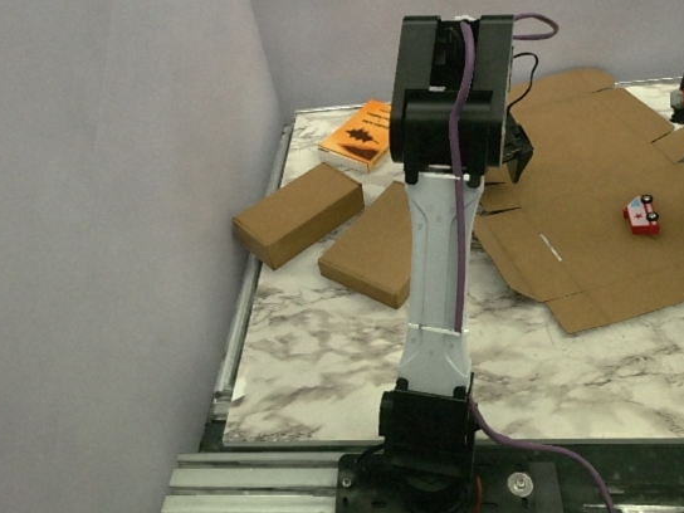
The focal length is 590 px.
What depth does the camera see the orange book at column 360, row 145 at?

I'd estimate 1046 mm.

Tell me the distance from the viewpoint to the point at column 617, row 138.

Around 979 mm.

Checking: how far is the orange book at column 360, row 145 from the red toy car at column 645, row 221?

About 477 mm apart.

